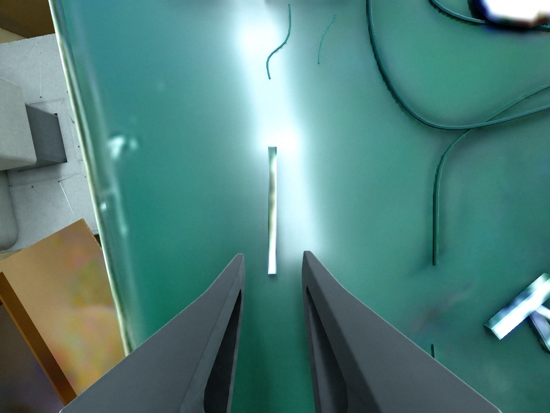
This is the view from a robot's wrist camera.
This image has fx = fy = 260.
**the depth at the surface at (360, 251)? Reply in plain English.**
The camera's distance to the surface at (360, 251) comes out to 16.3 centimeters.

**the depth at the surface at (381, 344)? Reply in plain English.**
The camera's distance to the surface at (381, 344) comes out to 5.4 centimeters.

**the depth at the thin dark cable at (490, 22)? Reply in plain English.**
The camera's distance to the thin dark cable at (490, 22) comes out to 15.9 centimeters.

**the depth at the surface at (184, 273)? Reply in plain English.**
The camera's distance to the surface at (184, 273) comes out to 16.2 centimeters.

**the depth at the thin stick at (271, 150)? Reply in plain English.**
The camera's distance to the thin stick at (271, 150) comes out to 15.6 centimeters.

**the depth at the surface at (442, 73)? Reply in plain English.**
The camera's distance to the surface at (442, 73) comes out to 16.1 centimeters.

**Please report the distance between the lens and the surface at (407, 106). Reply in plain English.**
Along the camera's viewing axis, the surface at (407, 106) is 15.8 centimeters out.

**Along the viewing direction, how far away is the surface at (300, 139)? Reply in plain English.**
Relative to the camera, the surface at (300, 139) sits at a depth of 16.1 centimeters.

